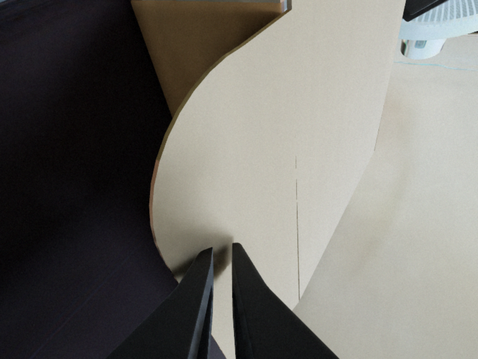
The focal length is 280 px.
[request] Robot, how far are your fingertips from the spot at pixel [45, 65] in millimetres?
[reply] 96 mm.
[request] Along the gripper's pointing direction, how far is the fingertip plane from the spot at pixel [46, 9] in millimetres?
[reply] 38 mm.
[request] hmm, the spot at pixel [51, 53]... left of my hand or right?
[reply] Left.
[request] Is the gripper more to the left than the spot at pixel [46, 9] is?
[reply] Nope.
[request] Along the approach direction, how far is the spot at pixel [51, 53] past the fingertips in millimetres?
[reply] 32 mm.
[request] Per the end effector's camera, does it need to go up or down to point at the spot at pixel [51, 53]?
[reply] Up.
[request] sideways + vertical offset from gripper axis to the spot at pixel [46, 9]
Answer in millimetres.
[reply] Left by 61 mm, up by 84 mm.
